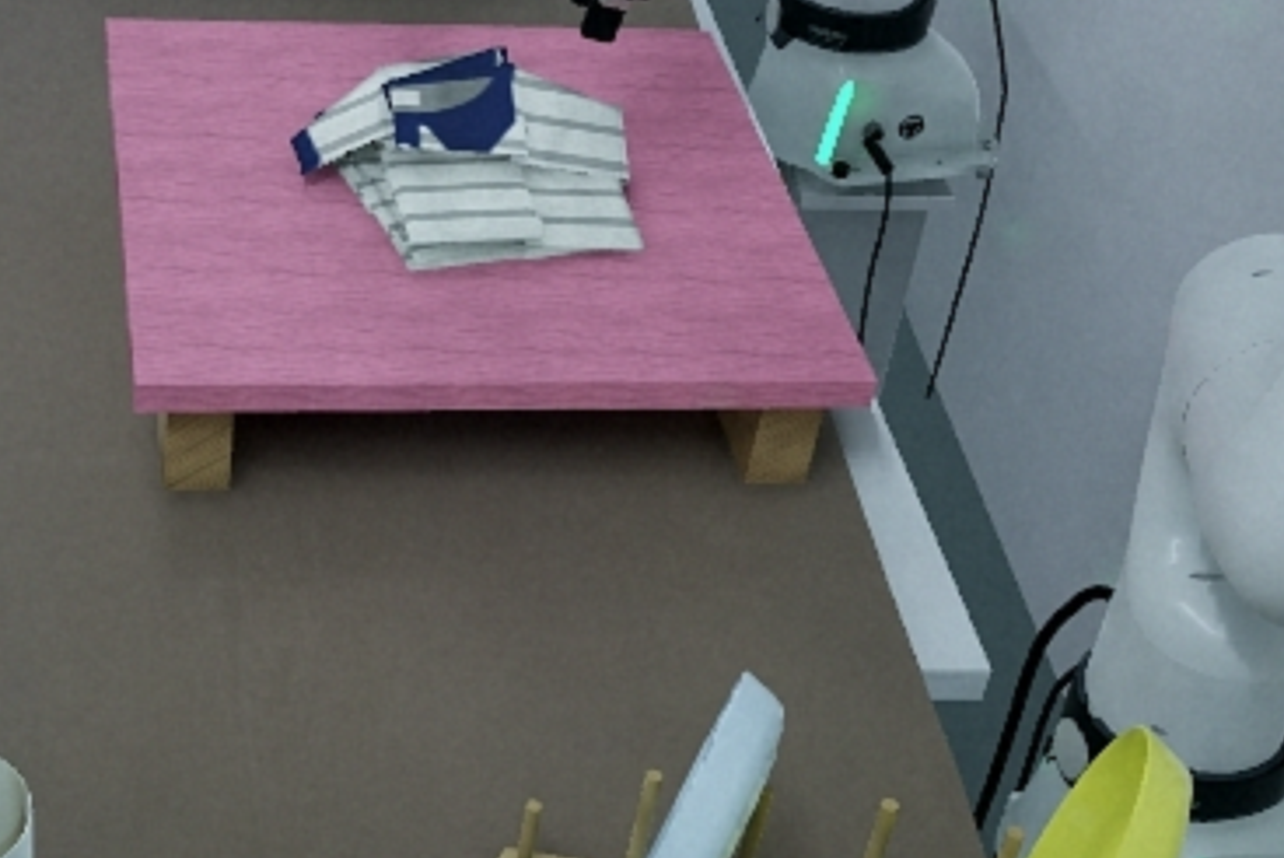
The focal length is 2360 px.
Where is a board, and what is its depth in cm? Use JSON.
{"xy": [204, 176], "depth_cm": 154.5}
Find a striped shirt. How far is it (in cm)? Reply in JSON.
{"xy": [544, 145], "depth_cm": 153.8}
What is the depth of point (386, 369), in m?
1.398
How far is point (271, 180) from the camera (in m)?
1.549
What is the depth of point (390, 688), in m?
1.328
